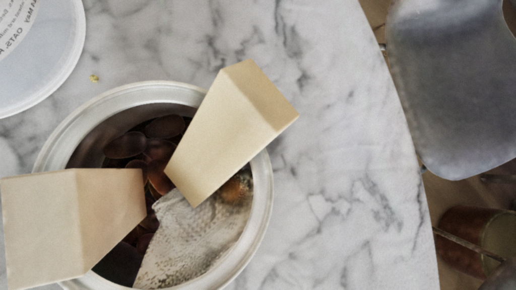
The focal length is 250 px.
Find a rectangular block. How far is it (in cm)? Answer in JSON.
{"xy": [206, 156], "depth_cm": 9.5}
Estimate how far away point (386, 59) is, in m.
1.114
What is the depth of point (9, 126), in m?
0.136
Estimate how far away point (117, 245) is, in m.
0.131
